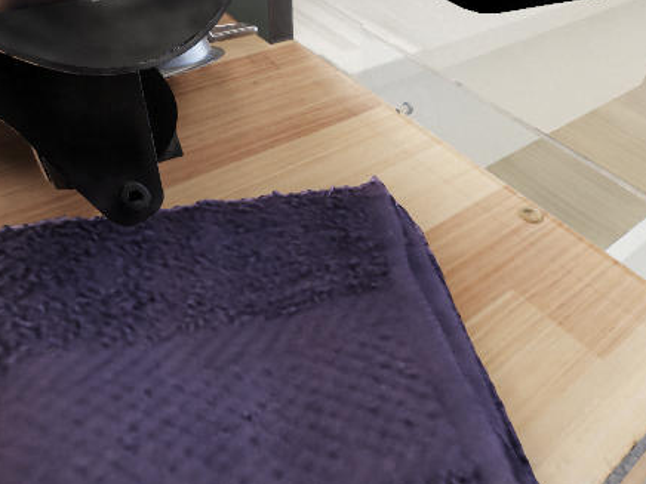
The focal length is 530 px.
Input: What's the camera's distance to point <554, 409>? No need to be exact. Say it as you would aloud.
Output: Five inches.
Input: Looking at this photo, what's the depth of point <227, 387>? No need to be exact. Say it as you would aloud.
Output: Four inches.
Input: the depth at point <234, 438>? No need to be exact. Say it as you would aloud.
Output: Four inches.
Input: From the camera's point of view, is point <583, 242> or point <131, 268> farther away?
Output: Point <583, 242>.
